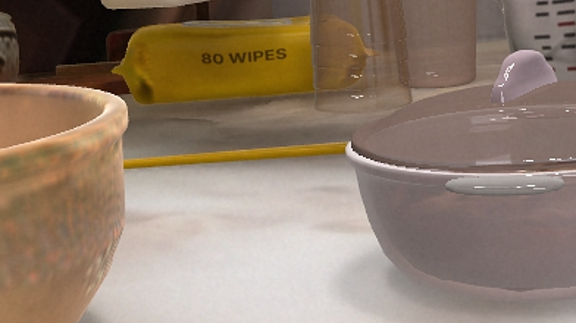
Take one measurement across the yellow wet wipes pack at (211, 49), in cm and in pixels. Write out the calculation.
Actual size ≈ 6.9 cm
Edge pixels: (209, 20), (215, 99)
Apparent size = √((215 − 209)² + (99 − 20)²) = 79 px
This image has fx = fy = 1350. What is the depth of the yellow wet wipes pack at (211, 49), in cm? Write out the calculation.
Distance from the camera = focal length × actual size ÷ apparent size = 1350 × 6.9 ÷ 79 = 117.9 cm
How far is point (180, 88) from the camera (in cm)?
115.6
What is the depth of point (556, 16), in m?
0.76
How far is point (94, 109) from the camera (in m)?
0.57
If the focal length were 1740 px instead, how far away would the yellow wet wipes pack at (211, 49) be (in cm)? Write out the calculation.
Distance from the camera = focal length × actual size ÷ apparent size = 1740 × 6.9 ÷ 79 = 152.0 cm
